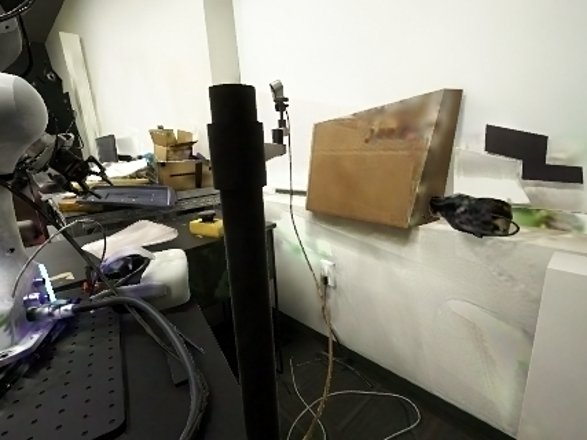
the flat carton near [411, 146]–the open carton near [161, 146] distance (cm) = 135
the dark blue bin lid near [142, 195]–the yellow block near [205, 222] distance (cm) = 53
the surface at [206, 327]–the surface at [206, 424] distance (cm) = 20
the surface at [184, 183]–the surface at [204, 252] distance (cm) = 83
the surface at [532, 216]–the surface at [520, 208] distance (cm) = 4
